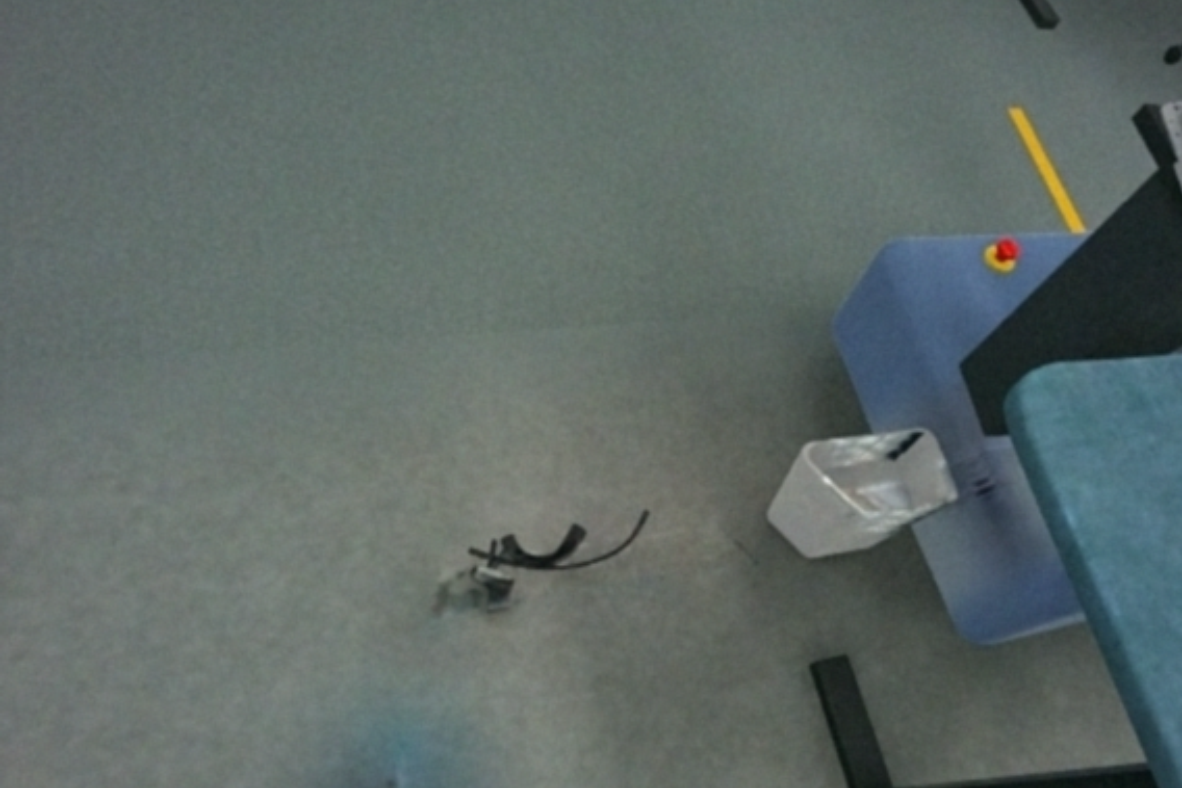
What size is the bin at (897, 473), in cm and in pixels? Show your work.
Real span ≈ 32.3 cm
Opposite edges: (770, 507), (950, 474)
Span in the image = √((950 - 770)² + (507 - 474)²) = 183 px
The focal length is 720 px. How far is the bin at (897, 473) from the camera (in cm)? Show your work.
Distance from the camera = focal length · real span / span in the image = 720 · 32.3 / 183 = 127.1 cm
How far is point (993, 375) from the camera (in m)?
1.151
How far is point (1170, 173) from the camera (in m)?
0.836
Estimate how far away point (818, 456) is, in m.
1.245
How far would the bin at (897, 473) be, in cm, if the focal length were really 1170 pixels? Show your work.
Distance from the camera = focal length · real span / span in the image = 1170 · 32.3 / 183 = 206.5 cm
